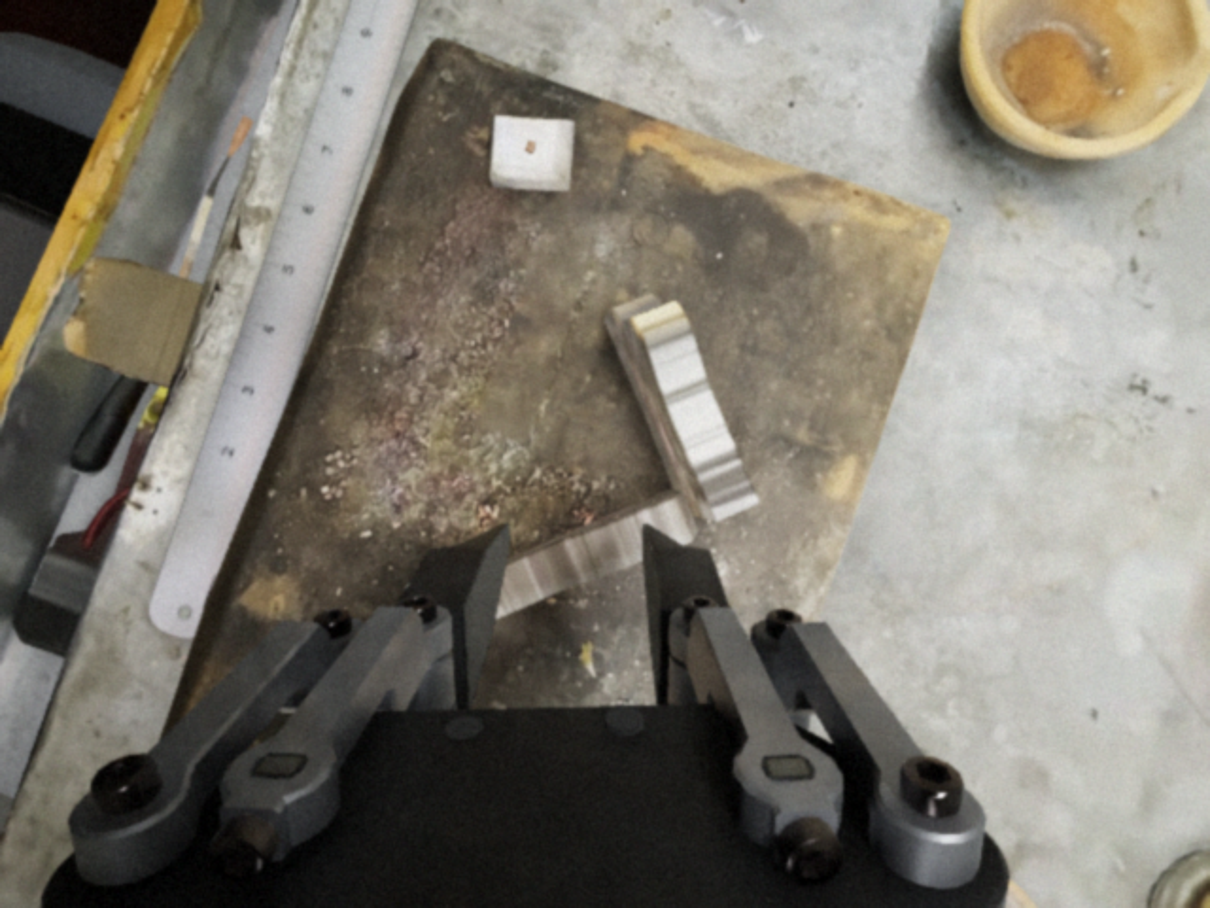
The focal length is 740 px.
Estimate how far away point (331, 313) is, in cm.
27.1
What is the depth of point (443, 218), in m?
0.28
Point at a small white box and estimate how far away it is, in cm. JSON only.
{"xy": [522, 167], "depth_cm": 26.9}
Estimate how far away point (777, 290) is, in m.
0.28
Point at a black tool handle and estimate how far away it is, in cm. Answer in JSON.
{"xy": [104, 434], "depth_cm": 48.8}
